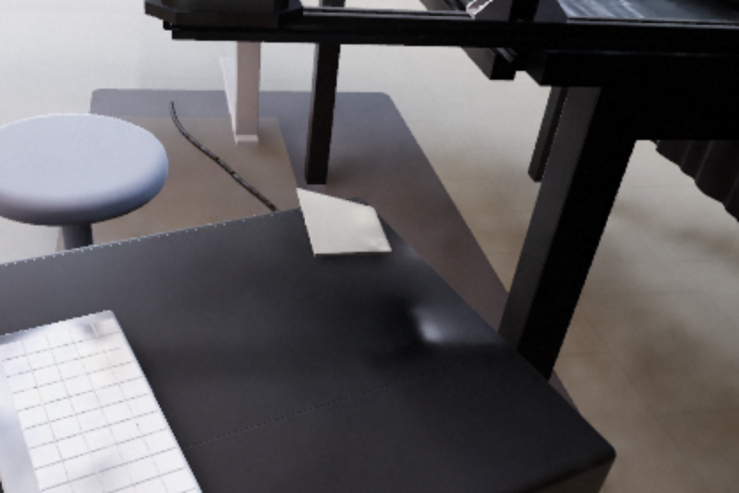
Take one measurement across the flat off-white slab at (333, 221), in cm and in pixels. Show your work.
Real size: about 8.1 cm
Edges: (304, 222), (378, 220)
Size in pixels = sqrt((378 - 304)^2 + (222 - 220)^2) = 74 px
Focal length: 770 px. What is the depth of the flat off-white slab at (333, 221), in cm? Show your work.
Depth = focal length * real size / size in pixels = 770 * 8.1 / 74 = 84.3 cm
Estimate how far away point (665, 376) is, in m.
1.46
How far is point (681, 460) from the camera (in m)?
1.29
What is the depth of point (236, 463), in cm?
55.8
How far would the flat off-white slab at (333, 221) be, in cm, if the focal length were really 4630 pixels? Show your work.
Depth = focal length * real size / size in pixels = 4630 * 8.1 / 74 = 506.8 cm
